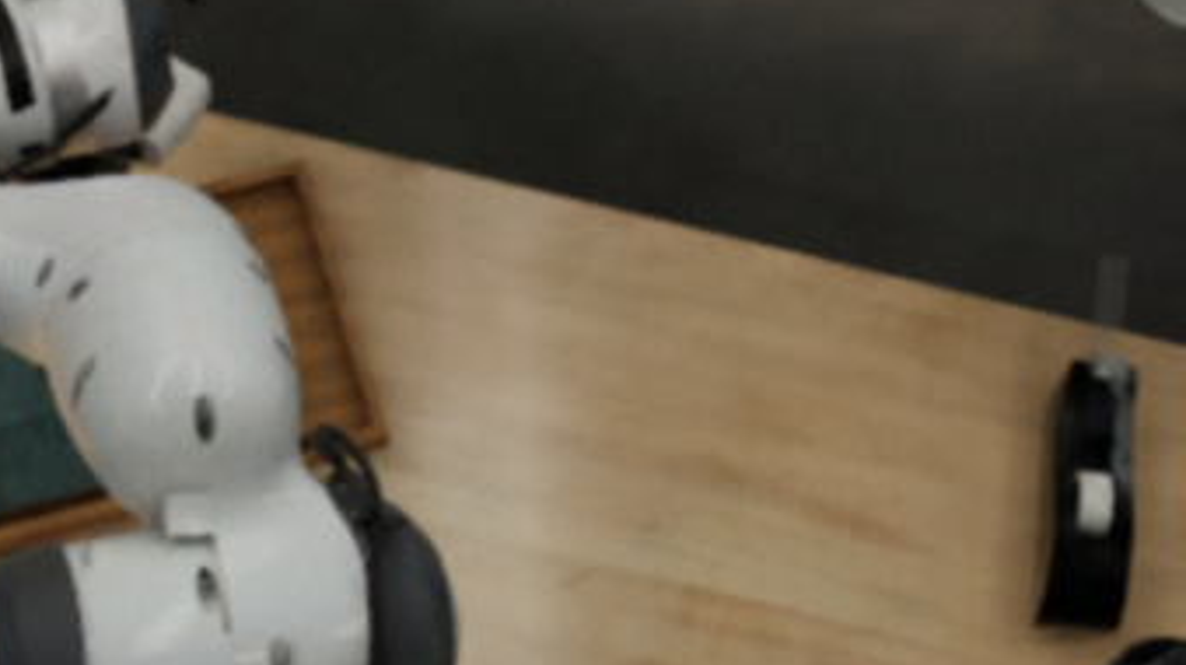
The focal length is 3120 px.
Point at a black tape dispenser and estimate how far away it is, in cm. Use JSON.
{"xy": [1072, 425], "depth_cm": 189.7}
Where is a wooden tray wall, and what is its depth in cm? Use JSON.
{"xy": [323, 253], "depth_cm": 195.1}
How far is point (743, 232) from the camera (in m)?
2.369
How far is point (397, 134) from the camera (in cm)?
235.3
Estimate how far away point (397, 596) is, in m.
1.335
